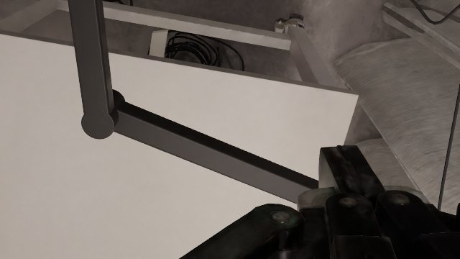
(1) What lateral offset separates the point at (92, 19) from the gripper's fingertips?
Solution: left: 0.142 m
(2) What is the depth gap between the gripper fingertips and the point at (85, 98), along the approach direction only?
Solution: 0.223 m
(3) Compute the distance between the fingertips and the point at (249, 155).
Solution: 0.284 m
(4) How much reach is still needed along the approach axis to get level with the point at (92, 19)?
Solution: 0.219 m
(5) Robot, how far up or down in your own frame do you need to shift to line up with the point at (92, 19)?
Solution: up: 0.023 m
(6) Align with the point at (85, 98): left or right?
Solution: left
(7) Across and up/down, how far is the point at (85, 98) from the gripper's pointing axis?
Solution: left: 0.156 m and down: 0.041 m
